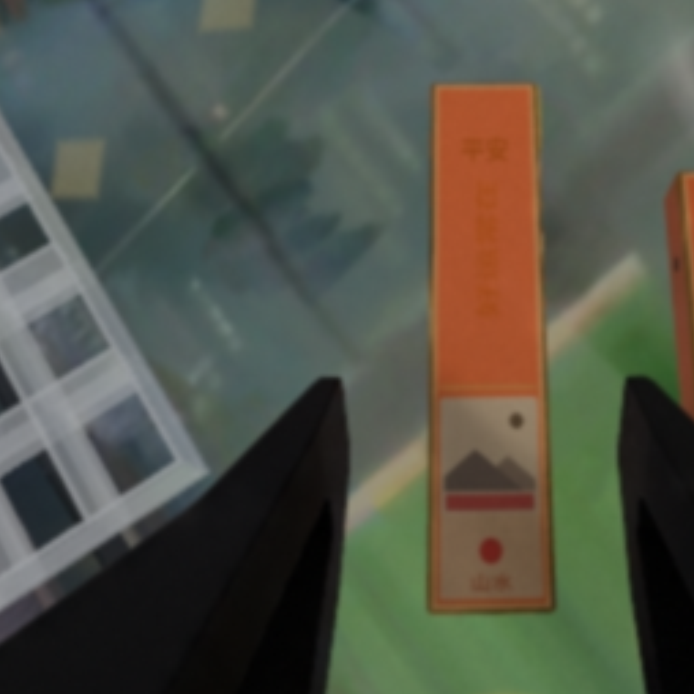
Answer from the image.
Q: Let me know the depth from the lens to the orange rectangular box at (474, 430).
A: 0.132 metres
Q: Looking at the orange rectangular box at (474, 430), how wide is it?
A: 0.017 metres
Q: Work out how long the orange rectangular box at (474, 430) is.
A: 0.080 metres
